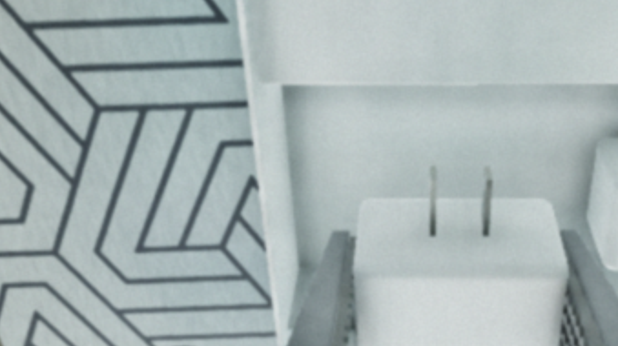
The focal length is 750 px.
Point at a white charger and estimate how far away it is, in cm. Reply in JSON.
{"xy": [456, 332], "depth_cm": 17.8}
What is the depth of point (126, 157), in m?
0.237
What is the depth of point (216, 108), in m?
0.228
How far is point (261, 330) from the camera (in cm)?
27.4
